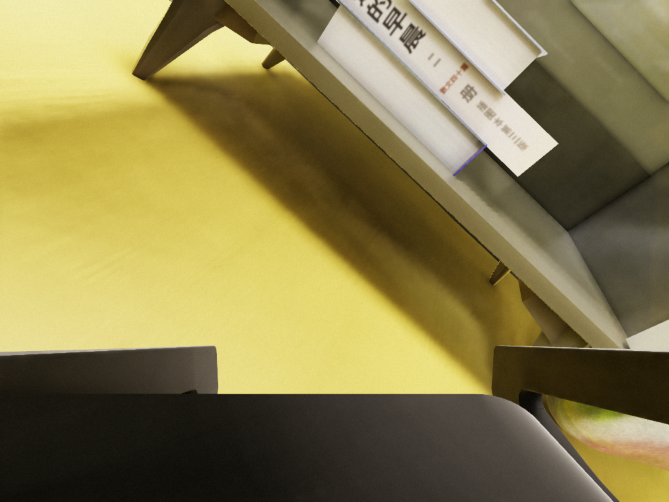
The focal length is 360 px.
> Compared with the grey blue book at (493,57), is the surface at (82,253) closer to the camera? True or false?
true
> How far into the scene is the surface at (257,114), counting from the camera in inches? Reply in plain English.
Approximately 17.9in.
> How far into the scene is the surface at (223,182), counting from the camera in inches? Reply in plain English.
The camera is 13.0in from the surface at (223,182).
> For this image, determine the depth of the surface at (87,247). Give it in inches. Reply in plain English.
8.4in or so.
